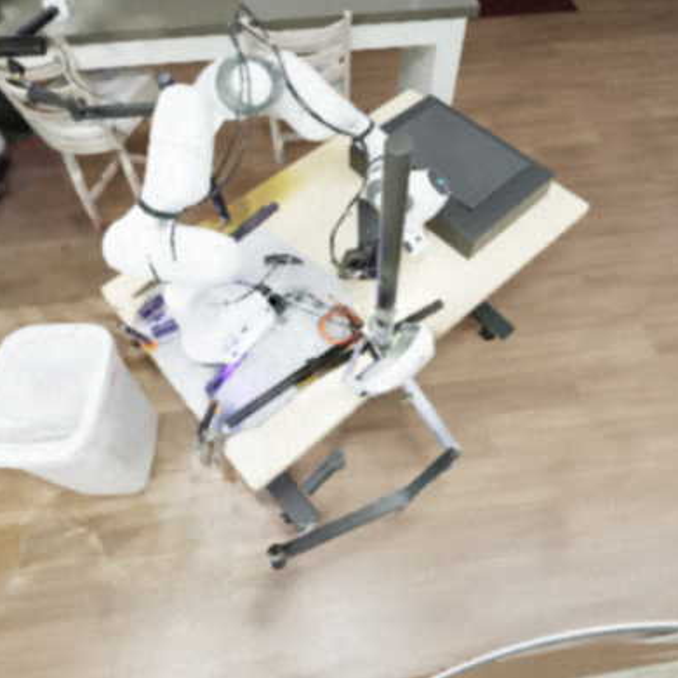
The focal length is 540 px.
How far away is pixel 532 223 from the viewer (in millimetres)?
1483

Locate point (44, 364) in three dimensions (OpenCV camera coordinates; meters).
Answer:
(-0.862, 0.055, 1.642)

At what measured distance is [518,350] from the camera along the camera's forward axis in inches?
83.81

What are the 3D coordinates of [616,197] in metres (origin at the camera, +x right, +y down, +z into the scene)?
(1.349, -0.703, 2.489)

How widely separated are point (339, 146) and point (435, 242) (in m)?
0.468

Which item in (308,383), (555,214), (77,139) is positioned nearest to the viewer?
(308,383)

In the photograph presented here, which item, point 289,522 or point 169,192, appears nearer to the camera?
point 169,192

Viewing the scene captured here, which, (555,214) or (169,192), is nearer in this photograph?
(169,192)

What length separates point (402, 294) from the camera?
1390mm

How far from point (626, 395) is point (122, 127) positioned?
2.128 metres

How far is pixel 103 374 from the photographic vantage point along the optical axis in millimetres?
1486

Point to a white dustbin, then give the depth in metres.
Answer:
(129,412), 1.719 metres

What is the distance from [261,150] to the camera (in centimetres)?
269.1

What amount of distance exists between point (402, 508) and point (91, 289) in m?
1.891

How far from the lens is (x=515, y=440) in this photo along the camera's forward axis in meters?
1.965

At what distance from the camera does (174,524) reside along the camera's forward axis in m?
1.873

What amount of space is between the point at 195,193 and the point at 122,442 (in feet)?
3.237

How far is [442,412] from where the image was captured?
2.020 meters
